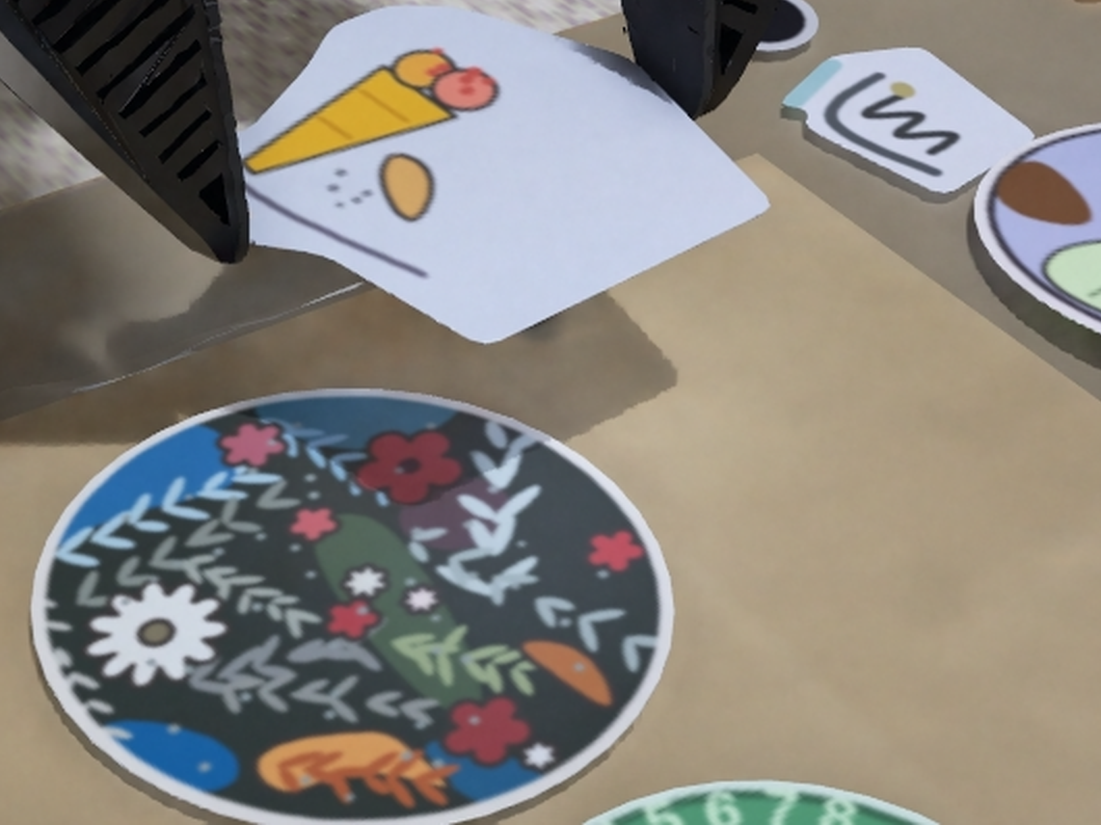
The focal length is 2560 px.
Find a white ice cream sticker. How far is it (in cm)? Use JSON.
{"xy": [458, 196], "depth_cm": 25.4}
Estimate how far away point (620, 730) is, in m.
0.227
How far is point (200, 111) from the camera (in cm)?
23.6
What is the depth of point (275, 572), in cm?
24.5
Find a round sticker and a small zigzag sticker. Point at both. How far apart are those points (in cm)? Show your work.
Round sticker: at (426, 564), depth ≈ 24.5 cm
Small zigzag sticker: at (940, 127), depth ≈ 31.2 cm
Difference across the image ≈ 8.0 cm
Depth difference = 31.2 − 24.5 = 6.7 cm
Total distance = √(difference across the image² + depth difference²) = √(8.0² + 6.7²) = 10.4 cm
